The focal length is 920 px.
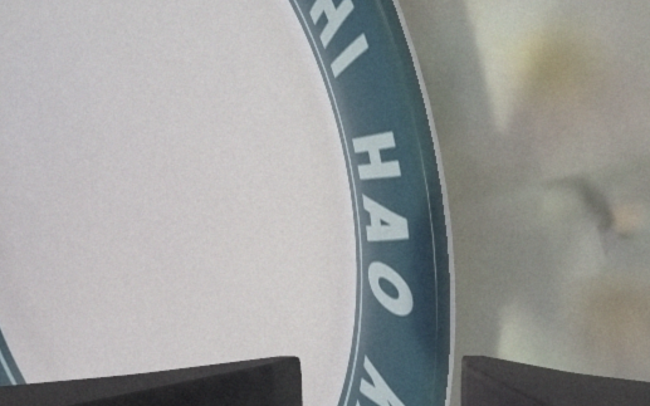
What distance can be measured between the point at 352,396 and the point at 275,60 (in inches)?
2.20

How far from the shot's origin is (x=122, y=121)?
7.45 inches

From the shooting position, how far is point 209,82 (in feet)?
0.549

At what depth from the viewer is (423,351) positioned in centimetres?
12.3

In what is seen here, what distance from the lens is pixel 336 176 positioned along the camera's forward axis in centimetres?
14.7

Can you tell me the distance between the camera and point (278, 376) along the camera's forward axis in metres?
0.085

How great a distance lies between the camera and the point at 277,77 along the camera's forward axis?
6.06 inches

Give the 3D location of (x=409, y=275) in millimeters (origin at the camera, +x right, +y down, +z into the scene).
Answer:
(11, 10, 123)

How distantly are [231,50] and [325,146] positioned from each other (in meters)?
0.027

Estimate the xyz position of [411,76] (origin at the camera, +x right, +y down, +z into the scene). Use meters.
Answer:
(0.011, -0.016, 0.116)

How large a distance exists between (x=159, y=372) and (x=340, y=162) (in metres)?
0.077

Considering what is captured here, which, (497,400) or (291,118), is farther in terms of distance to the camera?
(291,118)

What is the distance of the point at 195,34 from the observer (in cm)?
16.8

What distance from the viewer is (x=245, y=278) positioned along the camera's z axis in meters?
0.170

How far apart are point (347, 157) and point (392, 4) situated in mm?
29

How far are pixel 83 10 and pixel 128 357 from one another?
73 mm

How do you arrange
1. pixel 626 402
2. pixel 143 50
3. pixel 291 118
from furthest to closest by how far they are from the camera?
pixel 143 50, pixel 291 118, pixel 626 402

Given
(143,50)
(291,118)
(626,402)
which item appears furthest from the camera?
(143,50)

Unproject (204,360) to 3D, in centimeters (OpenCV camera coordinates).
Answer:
(-2.3, 3.0, 18.4)

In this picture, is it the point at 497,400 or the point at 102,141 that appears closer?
the point at 497,400

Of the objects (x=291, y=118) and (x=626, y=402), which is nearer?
(x=626, y=402)

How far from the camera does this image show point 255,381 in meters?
0.076
